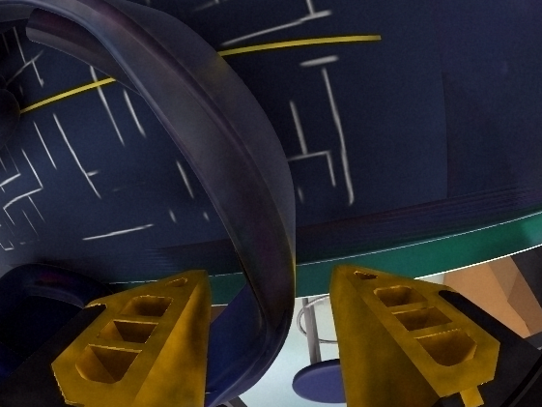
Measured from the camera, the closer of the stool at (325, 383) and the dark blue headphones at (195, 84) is the dark blue headphones.
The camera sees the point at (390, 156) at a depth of 9.9 cm.
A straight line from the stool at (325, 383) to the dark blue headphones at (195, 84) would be 91.6 cm long.
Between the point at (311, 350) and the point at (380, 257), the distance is 83.4 cm.
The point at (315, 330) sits 111.2 cm from the camera.
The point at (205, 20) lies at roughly 8.1 cm from the camera.
